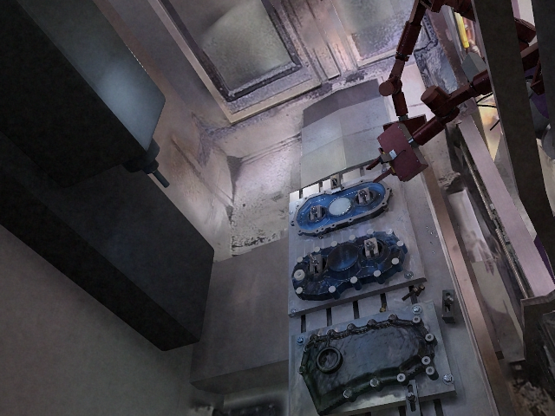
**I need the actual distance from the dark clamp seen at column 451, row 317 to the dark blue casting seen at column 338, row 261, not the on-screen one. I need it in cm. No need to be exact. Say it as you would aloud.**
Forty-three centimetres.

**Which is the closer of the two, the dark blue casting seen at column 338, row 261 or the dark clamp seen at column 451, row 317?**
The dark clamp.

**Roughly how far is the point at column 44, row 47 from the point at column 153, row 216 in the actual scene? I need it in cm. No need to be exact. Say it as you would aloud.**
Eighty-nine centimetres.

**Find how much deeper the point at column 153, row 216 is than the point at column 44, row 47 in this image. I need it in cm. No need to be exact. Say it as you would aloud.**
Seventy-six centimetres.

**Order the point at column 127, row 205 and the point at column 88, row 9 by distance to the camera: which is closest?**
The point at column 88, row 9.

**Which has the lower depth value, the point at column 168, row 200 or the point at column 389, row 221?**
The point at column 389, row 221.

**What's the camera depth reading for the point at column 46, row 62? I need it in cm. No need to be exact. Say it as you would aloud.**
One hundred twenty-eight centimetres.

